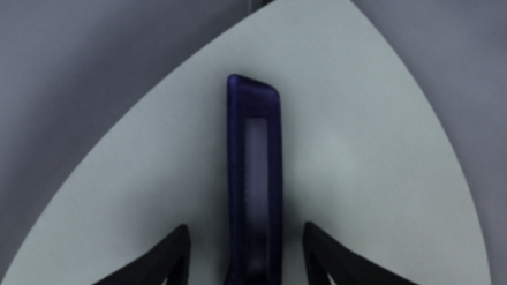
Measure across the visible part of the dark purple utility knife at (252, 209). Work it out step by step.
Physical span ≈ 2.5 cm
Endpoints: (228, 209), (283, 210)
Span in pixels = √((283 - 228)² + (210 - 209)²) = 55 px
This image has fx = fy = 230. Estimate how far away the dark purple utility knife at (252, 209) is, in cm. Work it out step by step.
Depth = focal length · physical span / span in pixels = 230 · 2.5 / 55 = 10.5 cm
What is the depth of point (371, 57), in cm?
11.4
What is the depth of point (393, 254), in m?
0.116
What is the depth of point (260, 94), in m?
0.100
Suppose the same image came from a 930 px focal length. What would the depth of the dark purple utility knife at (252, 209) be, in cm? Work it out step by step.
Depth = focal length · physical span / span in pixels = 930 · 2.5 / 55 = 42.3 cm
